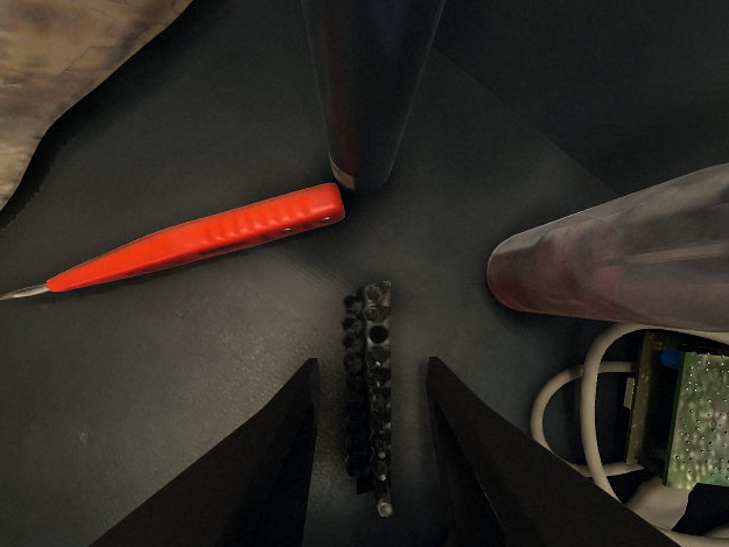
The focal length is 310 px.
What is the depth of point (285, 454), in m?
0.07
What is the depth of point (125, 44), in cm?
11.4
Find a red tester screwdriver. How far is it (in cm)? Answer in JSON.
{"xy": [279, 217], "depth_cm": 11.1}
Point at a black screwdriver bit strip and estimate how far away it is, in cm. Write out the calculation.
Location: (371, 360)
Edge pixels: (365, 286), (368, 492)
Size in the image = √((368 - 365)² + (492 - 286)²) = 206 px
Actual size ≈ 8.3 cm
Distance = focal length · actual size / size in the image = 310 · 8.3 / 206 = 12.5 cm
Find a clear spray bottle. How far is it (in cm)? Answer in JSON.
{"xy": [707, 225], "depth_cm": 5.0}
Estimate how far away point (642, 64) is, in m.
0.09
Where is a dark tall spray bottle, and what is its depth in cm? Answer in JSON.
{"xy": [367, 18], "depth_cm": 4.6}
